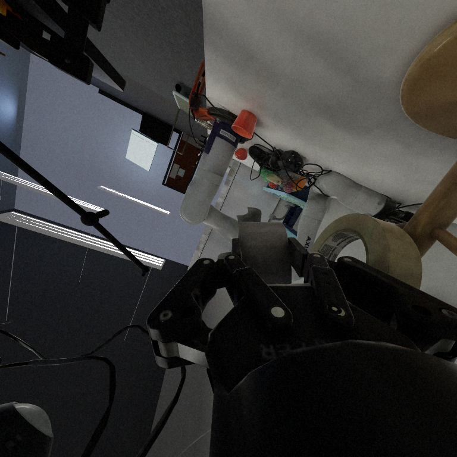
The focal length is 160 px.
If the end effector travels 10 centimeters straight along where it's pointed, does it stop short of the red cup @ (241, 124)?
Yes.
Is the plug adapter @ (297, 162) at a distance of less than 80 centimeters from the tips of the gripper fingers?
Yes.
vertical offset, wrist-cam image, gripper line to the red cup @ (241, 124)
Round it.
18 centimeters up.
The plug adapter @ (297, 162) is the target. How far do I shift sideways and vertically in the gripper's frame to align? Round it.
18 centimeters right; 10 centimeters up.
